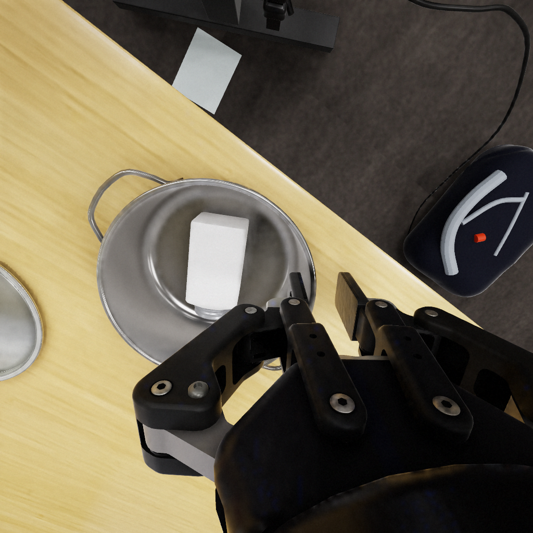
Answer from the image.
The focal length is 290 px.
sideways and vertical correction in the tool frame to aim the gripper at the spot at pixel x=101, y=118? 13.2 cm to the left / 9.2 cm up
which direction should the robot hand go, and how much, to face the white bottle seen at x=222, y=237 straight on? 5.6 cm to the left / 2.6 cm up
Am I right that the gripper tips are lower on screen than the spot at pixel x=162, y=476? no
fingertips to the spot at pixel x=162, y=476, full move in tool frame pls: 13.4 cm to the left / 23.0 cm down / 4.2 cm forward
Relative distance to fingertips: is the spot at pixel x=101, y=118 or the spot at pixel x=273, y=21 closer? the spot at pixel x=101, y=118
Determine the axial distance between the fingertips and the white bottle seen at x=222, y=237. 1.4 cm
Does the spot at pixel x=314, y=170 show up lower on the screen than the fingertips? no
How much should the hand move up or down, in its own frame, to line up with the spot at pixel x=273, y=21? 21.0 cm up
